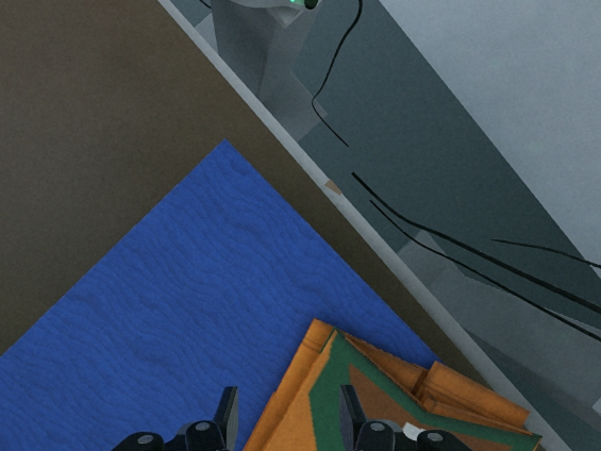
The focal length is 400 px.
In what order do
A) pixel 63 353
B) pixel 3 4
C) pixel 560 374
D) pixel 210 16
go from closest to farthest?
pixel 63 353
pixel 3 4
pixel 560 374
pixel 210 16

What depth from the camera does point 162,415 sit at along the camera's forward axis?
0.884 feet

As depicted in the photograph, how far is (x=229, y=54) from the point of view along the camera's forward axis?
0.79 meters

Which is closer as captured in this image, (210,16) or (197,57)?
(197,57)

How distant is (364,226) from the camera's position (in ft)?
1.22

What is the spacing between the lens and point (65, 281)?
13.11 inches

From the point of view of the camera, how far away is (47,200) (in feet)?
1.07

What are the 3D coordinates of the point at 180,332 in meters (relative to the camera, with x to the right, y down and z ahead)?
(-0.081, 0.072, 0.266)

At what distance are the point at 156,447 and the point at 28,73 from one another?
0.32m

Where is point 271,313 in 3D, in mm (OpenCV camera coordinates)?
(-20, 61, 275)

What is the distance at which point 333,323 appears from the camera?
0.928 feet

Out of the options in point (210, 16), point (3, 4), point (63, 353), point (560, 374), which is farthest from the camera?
point (210, 16)

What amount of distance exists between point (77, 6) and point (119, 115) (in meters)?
0.09

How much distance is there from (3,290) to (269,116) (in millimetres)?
271

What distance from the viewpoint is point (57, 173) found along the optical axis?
324 mm

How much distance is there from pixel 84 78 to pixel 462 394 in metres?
0.39

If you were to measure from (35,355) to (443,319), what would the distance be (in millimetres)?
341

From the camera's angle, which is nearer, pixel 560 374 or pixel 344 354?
pixel 344 354

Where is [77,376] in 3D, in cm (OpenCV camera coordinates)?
(-14.8, 9.9, 25.8)

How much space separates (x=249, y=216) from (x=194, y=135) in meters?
0.12

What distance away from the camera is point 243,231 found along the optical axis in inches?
10.51

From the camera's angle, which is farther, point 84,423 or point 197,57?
point 197,57

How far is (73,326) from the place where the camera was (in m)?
0.26
